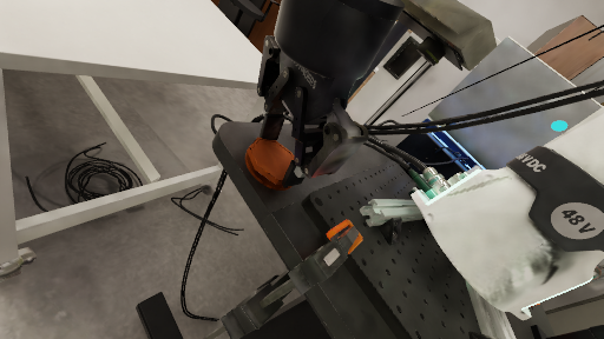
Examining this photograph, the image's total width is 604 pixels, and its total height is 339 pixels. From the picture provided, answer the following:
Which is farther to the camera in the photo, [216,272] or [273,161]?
[216,272]

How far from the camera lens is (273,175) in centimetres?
23.6

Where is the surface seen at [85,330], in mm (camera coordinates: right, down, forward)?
(-632, 470, 681)

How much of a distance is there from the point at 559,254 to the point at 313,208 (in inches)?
9.14

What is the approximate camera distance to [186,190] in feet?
3.890

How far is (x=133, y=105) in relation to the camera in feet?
4.395

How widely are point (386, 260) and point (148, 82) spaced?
5.964ft

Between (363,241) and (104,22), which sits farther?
(104,22)

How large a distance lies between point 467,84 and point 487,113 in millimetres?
461

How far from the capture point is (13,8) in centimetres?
34.9

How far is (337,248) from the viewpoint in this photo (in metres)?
0.175

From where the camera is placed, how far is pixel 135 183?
1050 millimetres

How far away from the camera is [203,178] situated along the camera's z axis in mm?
1078

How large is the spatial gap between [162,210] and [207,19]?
0.800 meters

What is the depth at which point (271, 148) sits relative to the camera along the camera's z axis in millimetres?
269

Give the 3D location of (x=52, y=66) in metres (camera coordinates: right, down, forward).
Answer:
(-0.364, -0.151, 0.340)

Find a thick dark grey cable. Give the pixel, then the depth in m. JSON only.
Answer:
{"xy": [375, 141], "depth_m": 0.451}

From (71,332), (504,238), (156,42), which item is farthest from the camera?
(71,332)
